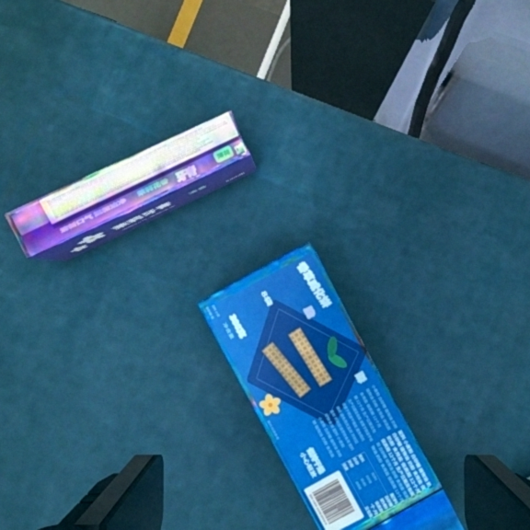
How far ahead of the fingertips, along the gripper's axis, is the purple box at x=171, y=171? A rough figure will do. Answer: 20 cm.
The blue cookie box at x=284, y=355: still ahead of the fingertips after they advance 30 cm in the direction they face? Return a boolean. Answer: False
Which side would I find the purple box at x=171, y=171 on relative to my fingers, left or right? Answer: Left.
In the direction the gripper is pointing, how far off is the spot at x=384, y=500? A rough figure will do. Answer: 20 cm.
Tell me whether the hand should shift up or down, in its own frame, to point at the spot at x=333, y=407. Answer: Down.
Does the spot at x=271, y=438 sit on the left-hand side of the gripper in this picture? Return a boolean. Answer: True
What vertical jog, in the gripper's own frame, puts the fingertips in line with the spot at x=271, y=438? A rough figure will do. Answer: 6 cm down.
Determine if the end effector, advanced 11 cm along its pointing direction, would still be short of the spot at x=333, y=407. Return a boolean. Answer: True
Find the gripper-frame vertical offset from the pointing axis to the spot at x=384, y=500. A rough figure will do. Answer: 11 cm down.
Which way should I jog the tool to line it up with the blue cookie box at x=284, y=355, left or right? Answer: Left.
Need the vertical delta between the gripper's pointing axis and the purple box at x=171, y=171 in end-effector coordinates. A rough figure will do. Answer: 14 cm up.
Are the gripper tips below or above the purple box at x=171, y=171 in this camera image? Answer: Below.
